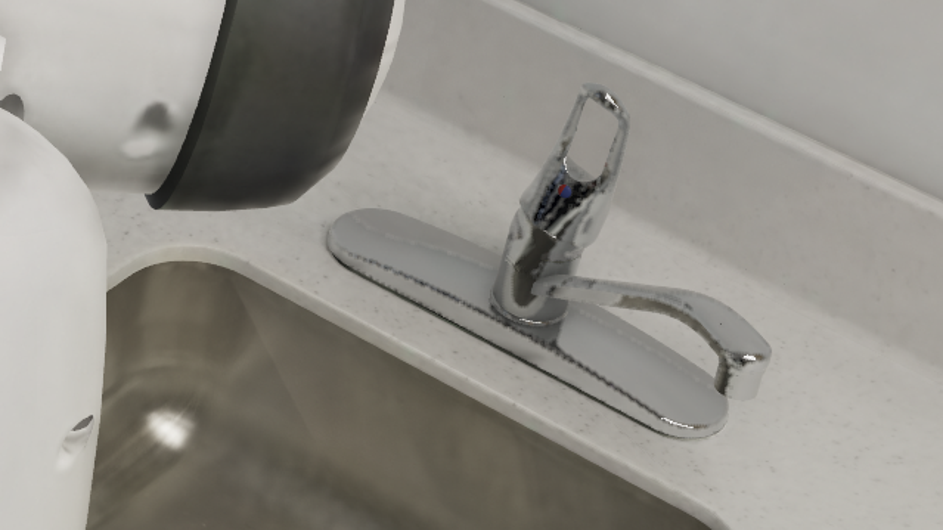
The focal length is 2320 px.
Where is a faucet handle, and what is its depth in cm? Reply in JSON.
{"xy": [568, 211], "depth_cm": 124.1}
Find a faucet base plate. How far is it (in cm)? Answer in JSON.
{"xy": [675, 400], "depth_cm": 126.4}
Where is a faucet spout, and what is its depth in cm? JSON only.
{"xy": [750, 363], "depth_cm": 108.5}
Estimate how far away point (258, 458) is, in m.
1.37
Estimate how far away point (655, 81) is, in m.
1.36
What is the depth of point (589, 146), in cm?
140.8
